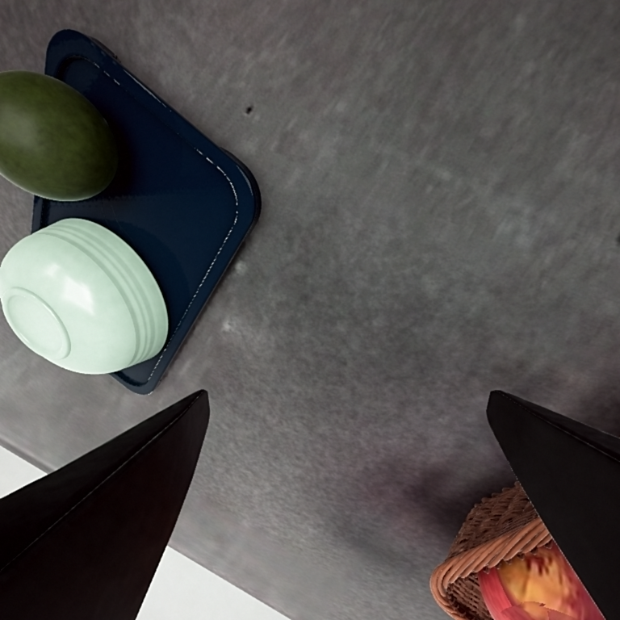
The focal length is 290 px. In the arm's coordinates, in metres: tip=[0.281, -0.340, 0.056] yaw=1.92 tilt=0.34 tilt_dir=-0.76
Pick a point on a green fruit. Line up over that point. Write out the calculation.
Green fruit: pixel (44, 163)
Spot straight below the gripper: (382, 274)
Gap right in the picture ≈ -0.178 m
Gap up in the picture ≈ 0.064 m
Picture right, in the arm's axes = (cos(yaw), sin(yaw)) = (cos(1.92), sin(1.92)) = (-0.342, 0.940)
Picture up, in the arm's axes = (-sin(yaw), cos(yaw)) = (-0.940, -0.342)
Move = gap right × picture right + gap up × picture up = -0.178 × (-0.342, 0.940) + 0.064 × (-0.940, -0.342) = (0.001, -0.189) m
New position = tip + move = (0.281, -0.340) + (0.001, -0.189) = (0.282, -0.529) m
Length of the move = √(0.001² + (-0.189)²) = 0.189 m
Lined up before moving (within 0.02 m)? 0.189 ≥ 0.02, so no
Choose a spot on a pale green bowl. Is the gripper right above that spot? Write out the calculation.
Pale green bowl: pixel (109, 319)
Spot straight below the gripper: (382, 274)
Gap right in the picture ≈ -0.186 m
Gap up in the picture ≈ -0.038 m
Picture right, in the arm's axes = (cos(yaw), sin(yaw)) = (cos(1.92), sin(1.92)) = (-0.342, 0.940)
Picture up, in the arm's axes = (-sin(yaw), cos(yaw)) = (-0.940, -0.342)
Move = gap right × picture right + gap up × picture up = -0.186 × (-0.342, 0.940) + (-0.038) × (-0.940, -0.342) = (0.099, -0.162) m
New position = tip + move = (0.281, -0.340) + (0.099, -0.162) = (0.380, -0.502) m
Length of the move = √(0.099² + (-0.162)²) = 0.190 m
Lined up (within 0.02 m)? 0.190 ≥ 0.02, so no
